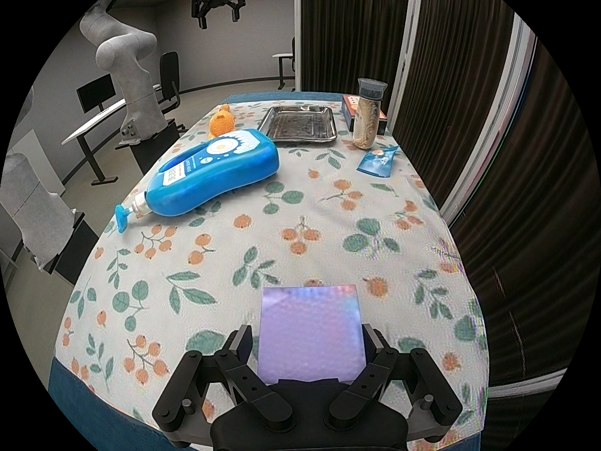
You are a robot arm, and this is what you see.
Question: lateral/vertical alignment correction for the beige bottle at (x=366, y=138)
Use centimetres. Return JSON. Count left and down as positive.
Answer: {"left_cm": -13.1, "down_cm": -25.1}

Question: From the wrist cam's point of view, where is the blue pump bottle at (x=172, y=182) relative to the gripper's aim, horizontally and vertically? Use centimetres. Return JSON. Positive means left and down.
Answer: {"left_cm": 18.6, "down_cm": -14.2}

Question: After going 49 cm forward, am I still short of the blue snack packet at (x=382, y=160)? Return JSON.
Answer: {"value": false}

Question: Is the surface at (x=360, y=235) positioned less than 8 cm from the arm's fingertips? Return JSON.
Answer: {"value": false}

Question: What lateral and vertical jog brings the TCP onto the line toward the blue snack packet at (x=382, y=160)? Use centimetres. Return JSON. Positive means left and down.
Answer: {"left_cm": -14.8, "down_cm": -19.5}

